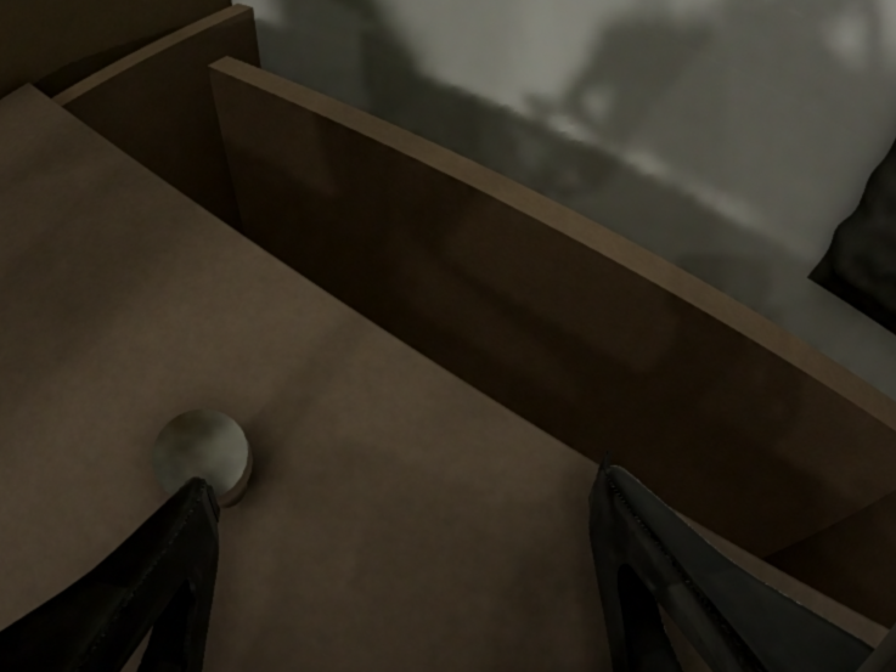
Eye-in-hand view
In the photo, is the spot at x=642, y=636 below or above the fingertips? below
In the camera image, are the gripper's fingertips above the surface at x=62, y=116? no
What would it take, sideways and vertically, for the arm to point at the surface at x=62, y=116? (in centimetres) 17.0 to the left / 4.3 up
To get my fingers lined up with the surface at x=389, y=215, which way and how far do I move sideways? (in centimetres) 0.6 to the left
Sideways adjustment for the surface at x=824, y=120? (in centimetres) 18.0 to the right
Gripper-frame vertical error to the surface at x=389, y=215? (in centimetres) 4.2 down
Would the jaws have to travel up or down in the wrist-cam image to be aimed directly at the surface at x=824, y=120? up
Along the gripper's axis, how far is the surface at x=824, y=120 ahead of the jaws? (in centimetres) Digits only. 11.8
